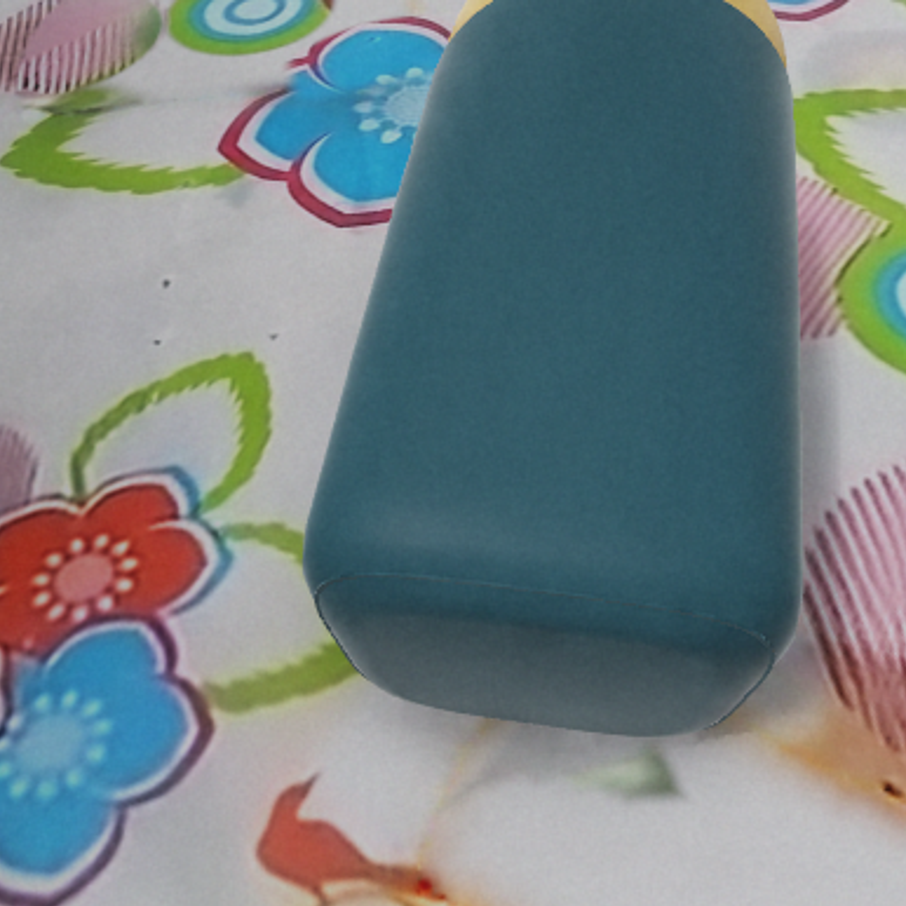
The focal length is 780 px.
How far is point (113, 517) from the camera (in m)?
0.143
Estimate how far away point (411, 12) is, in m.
0.229
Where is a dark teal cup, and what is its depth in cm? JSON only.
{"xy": [479, 501], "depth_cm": 7.5}
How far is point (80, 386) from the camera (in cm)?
15.9
